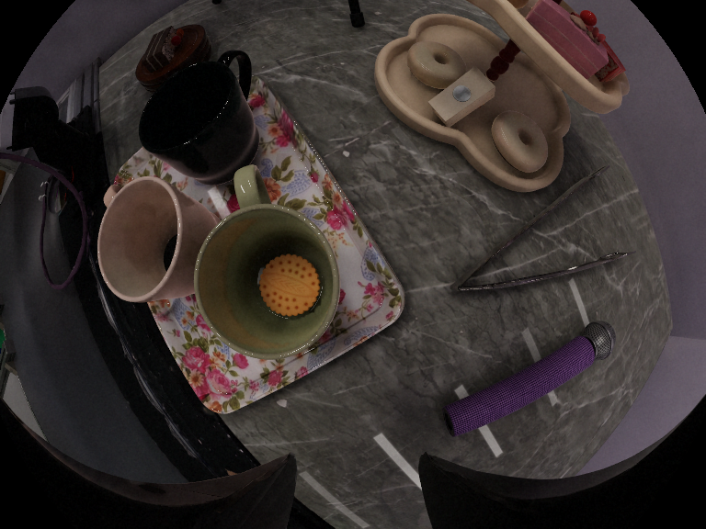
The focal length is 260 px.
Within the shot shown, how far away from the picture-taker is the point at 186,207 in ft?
0.478

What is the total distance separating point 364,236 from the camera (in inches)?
8.51

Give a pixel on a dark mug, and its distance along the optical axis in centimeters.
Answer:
[198, 142], 14.7 centimeters

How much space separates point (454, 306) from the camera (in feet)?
0.763

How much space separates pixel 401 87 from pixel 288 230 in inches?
7.87

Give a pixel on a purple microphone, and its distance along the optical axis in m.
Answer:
(473, 405), 0.199 m

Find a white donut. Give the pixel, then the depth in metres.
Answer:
[526, 140], 0.225 metres

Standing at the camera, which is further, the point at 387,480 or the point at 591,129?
the point at 591,129

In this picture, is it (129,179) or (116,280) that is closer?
(116,280)

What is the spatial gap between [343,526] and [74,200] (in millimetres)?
546

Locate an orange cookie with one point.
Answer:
(299, 286)

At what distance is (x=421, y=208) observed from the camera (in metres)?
0.237

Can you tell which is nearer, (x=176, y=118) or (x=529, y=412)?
(x=176, y=118)

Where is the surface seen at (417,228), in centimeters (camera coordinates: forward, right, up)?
(23.6, 5.9, 3.3)

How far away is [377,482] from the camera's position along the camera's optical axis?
0.218 metres

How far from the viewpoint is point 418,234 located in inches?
9.27

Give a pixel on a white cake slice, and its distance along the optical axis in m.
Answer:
[478,87], 0.188 m

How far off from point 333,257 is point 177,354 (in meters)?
0.189

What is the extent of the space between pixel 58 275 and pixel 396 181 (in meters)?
0.478

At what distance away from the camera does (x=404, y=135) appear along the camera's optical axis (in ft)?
0.793

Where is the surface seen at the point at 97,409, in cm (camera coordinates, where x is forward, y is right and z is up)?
(20.1, -35.2, -20.0)

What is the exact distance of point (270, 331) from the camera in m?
0.193
